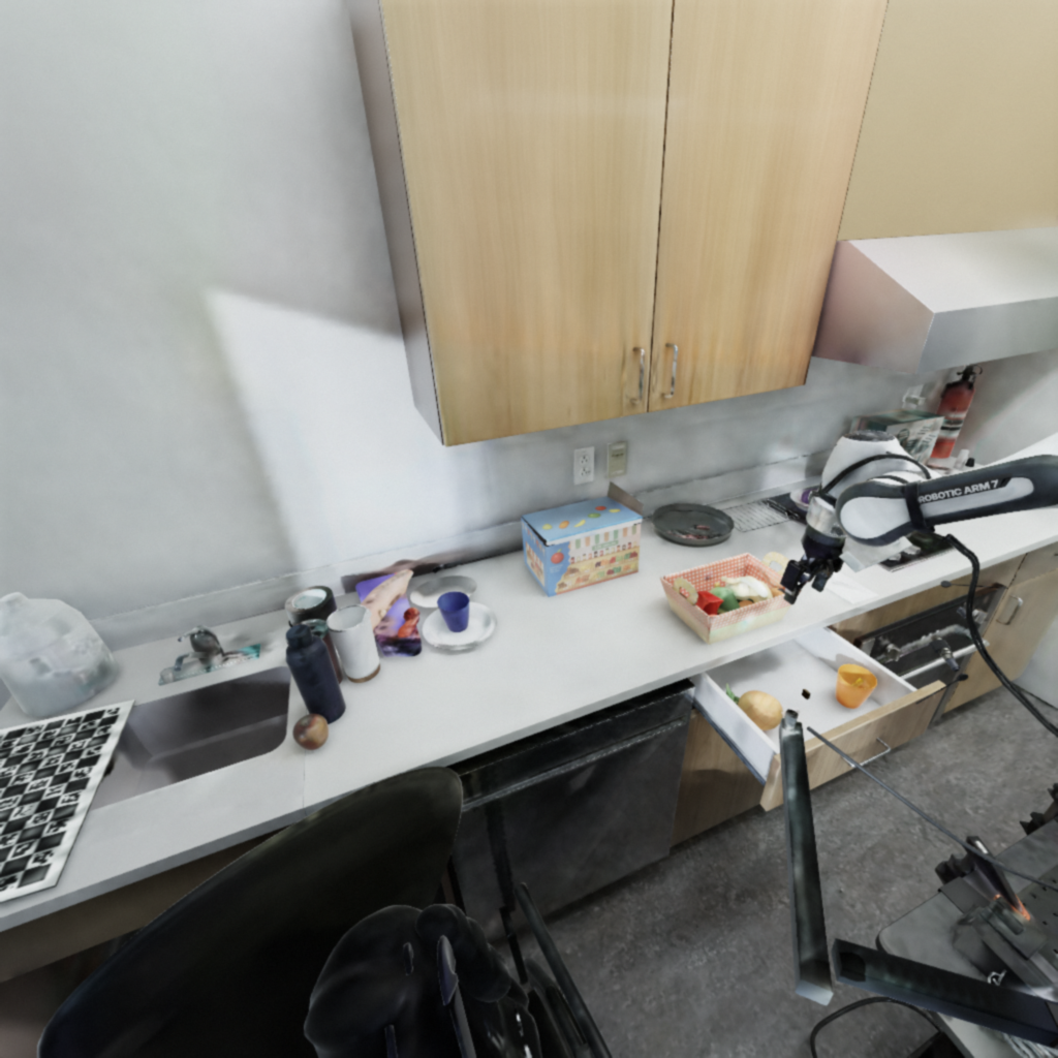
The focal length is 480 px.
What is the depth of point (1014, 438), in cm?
182.9
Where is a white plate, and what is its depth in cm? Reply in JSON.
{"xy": [445, 639], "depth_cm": 117.6}
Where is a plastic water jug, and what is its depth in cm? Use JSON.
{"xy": [57, 661], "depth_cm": 101.4}
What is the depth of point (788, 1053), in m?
1.135
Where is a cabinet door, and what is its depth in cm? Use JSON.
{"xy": [753, 329], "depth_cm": 105.5}
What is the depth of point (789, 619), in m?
1.171
